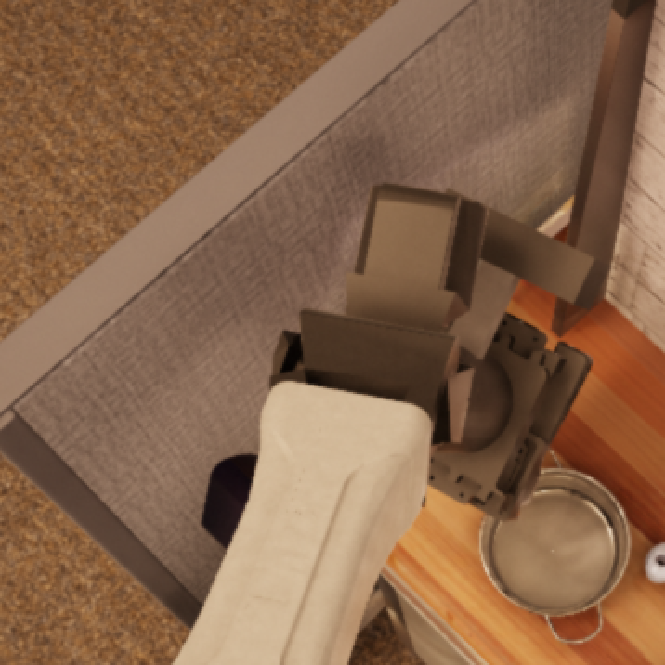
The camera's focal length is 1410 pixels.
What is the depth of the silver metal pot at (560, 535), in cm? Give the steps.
True size ≈ 9.5 cm
Opposite edges: (515, 605), (609, 488)
Apparent size = √((609 - 515)² + (605 - 488)²) = 150 px
Distance from the camera = focal length × true size / apparent size = 1410 × 9.5 / 150 = 89.3 cm
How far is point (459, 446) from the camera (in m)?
0.714
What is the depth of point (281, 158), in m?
0.732
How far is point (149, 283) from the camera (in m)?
0.707
